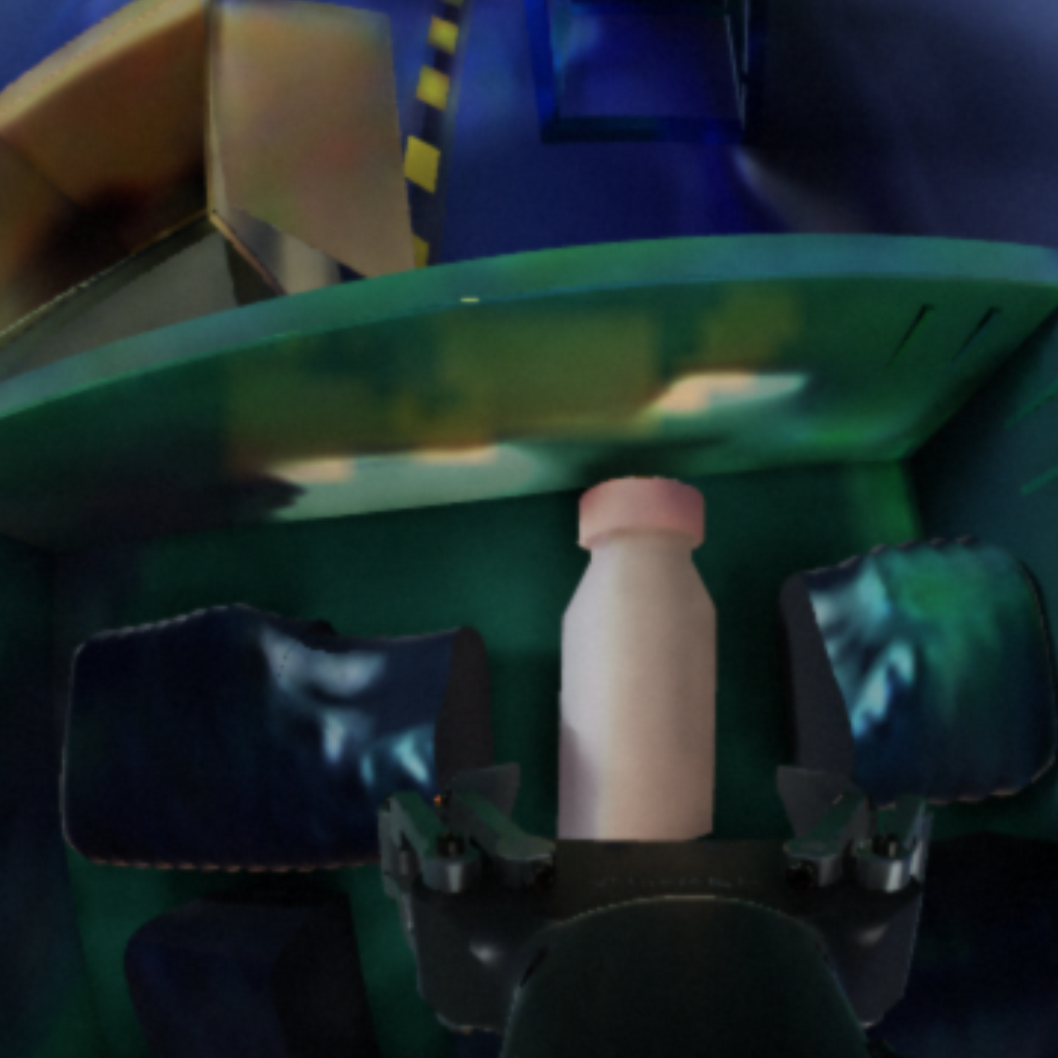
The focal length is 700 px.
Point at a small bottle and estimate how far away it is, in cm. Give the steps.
Position in the image: (636, 651)
Edges: (561, 657), (714, 657)
Size in pixels = 714 − 561 = 153 px
Actual size ≈ 6.7 cm
Depth = focal length × actual size ÷ size in pixels = 700 × 6.7 ÷ 153 = 30.7 cm
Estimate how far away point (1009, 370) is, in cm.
25.6
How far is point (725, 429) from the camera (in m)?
0.317
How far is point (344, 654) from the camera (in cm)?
29.7
